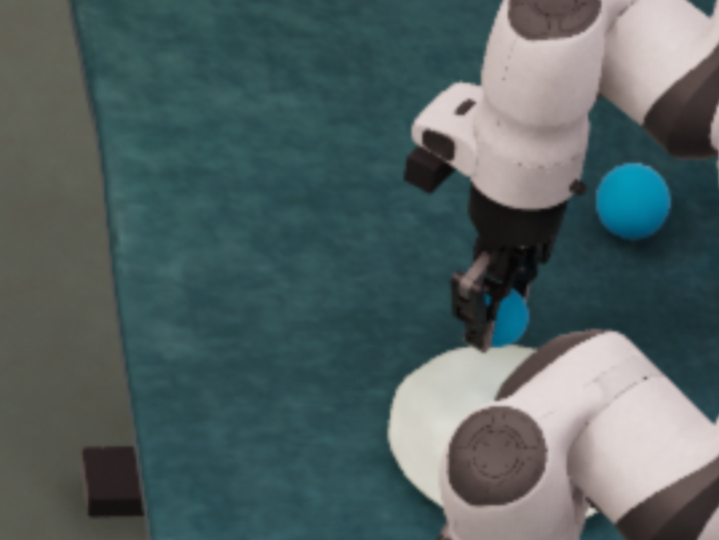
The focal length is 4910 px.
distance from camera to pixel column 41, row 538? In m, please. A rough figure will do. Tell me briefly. Estimated at 4.7 m.
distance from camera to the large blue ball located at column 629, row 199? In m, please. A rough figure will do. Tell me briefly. Estimated at 4.0 m.
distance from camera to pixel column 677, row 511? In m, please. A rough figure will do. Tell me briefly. Estimated at 3.3 m.
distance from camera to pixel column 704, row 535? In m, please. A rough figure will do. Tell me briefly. Estimated at 3.3 m.
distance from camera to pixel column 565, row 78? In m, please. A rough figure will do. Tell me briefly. Estimated at 3.6 m.
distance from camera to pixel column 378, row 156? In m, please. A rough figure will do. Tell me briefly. Estimated at 4.1 m.
